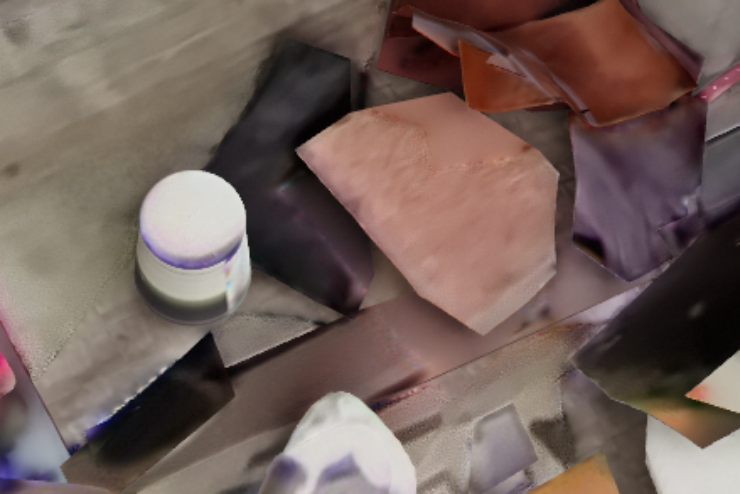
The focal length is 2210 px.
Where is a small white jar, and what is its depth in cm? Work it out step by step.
Position in the image: (174, 262)
Endpoints: (136, 248), (247, 248)
Size in pixels = 247 - 136 = 111 px
Physical size ≈ 7.5 cm
Distance from the camera = focal length * physical size / size in pixels = 2210 * 7.5 / 111 = 149.3 cm
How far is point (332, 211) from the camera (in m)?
1.587
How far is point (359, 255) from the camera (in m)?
1.574
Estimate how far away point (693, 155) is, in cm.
161.4
